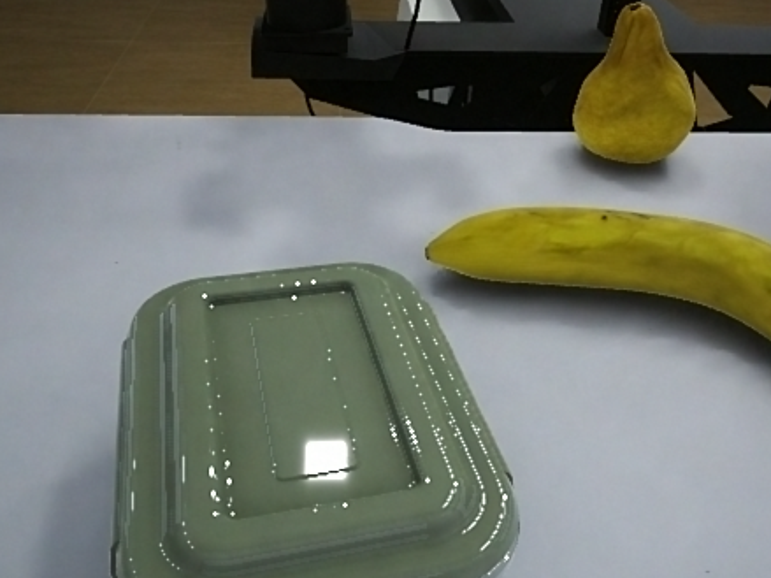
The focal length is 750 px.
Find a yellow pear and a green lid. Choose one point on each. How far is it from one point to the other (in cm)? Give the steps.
Yellow pear: at (645, 125), depth ≈ 45.6 cm
Green lid: at (339, 482), depth ≈ 19.4 cm
Offset across the image ≈ 23.5 cm
Depth offset = 45.6 − 19.4 = 26.2 cm
Straight-line distance = √(offset across the image² + depth offset²) = √(23.5² + 26.2²) = 35.2 cm
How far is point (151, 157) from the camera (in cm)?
47.1
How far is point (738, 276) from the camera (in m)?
0.34
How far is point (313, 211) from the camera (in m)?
0.42
